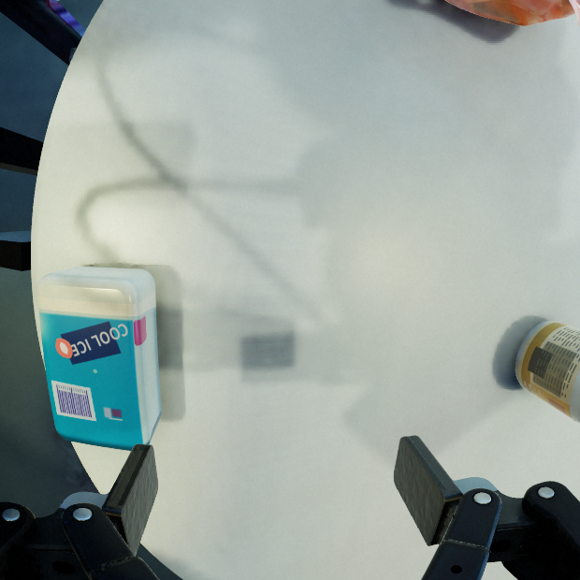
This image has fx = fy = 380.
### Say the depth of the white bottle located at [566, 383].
The white bottle located at [566, 383] sits 188 mm from the camera.

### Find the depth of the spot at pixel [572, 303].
As far as I can tell, the spot at pixel [572, 303] is 244 mm from the camera.

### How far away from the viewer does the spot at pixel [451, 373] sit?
The range from the camera to the spot at pixel [451, 373] is 239 mm.

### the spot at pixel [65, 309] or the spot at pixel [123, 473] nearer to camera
Of the spot at pixel [123, 473] and the spot at pixel [65, 309], the one nearer the lens is the spot at pixel [123, 473].

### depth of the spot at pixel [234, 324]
The estimated depth of the spot at pixel [234, 324] from the camera is 216 mm.

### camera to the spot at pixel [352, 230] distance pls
The camera is separated from the spot at pixel [352, 230] by 213 mm.

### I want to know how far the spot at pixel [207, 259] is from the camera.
Relative to the camera, the spot at pixel [207, 259] sits at a depth of 207 mm.

